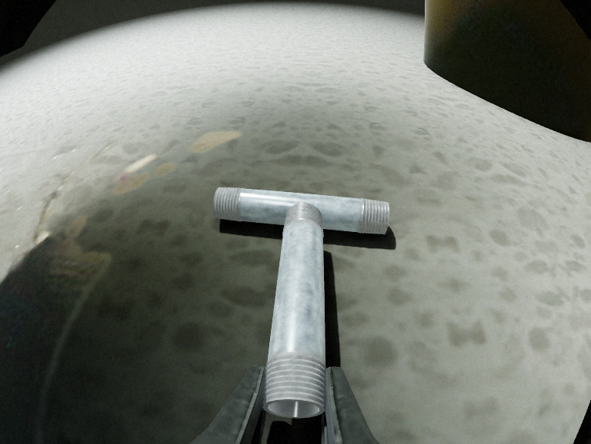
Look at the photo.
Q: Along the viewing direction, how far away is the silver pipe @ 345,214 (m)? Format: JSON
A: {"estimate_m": 0.165}
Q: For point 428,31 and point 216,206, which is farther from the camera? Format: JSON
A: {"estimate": "point 428,31"}
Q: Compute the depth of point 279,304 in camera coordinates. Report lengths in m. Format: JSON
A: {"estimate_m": 0.107}
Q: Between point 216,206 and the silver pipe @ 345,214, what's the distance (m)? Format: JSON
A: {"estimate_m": 0.073}
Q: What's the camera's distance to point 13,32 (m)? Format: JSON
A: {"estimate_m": 0.009}
